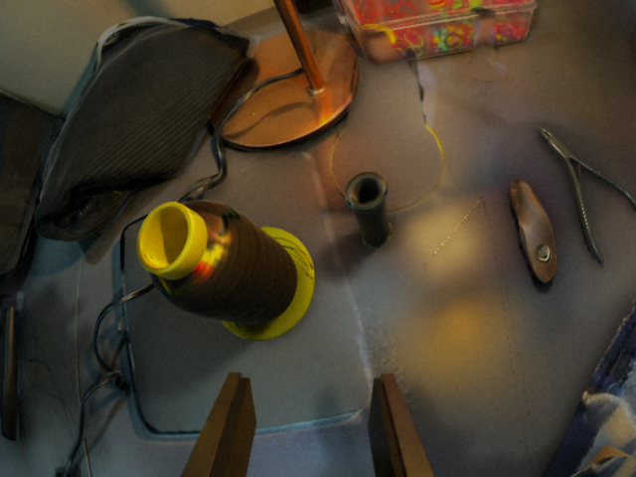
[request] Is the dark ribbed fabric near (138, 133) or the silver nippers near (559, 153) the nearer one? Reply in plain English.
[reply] Of the dark ribbed fabric near (138, 133) and the silver nippers near (559, 153), nearest the camera position is the silver nippers.
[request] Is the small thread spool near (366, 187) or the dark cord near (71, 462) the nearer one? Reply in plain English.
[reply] Of the small thread spool near (366, 187) and the dark cord near (71, 462), nearest the camera position is the small thread spool.
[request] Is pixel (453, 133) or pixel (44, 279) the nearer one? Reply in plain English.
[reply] Of pixel (453, 133) and pixel (44, 279), nearest the camera position is pixel (453, 133).
